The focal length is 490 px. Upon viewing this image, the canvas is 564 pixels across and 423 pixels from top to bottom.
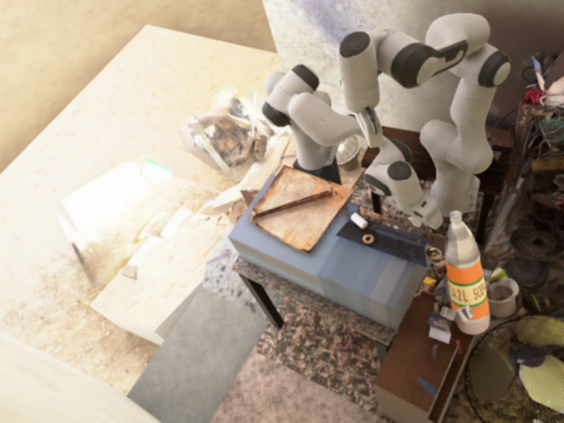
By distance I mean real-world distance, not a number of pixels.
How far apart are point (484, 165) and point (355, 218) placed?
44.1 centimetres

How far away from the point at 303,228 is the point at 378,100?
0.650m

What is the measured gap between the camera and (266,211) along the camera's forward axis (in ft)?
5.807

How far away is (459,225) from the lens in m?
1.464

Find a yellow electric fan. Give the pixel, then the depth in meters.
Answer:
[489,382], 1.648 meters

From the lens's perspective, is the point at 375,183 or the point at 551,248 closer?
the point at 375,183

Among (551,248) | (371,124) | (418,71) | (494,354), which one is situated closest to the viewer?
(418,71)

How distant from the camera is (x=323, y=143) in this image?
1521mm

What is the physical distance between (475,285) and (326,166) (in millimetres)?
873

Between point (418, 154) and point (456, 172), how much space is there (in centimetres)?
48.9

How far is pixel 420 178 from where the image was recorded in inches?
83.67

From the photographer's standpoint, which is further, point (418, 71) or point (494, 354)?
point (494, 354)

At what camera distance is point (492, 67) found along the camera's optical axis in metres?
1.313

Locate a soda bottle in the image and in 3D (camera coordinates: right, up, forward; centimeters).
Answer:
(458, 245), at (53.2, -10.2, 147.4)

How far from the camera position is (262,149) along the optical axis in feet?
10.602

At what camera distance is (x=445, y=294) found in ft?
5.475

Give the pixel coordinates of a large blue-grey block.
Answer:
(269,257)

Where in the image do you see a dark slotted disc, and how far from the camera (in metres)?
(551, 247), 1.836 metres

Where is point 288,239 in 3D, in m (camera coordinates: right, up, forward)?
(0.023, -0.097, 1.711)

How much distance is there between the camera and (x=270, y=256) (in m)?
1.714

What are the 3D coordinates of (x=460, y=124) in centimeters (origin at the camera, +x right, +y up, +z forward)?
(56.0, 27.2, 153.7)

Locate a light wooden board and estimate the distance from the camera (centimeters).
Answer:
[294,202], 177.0 centimeters
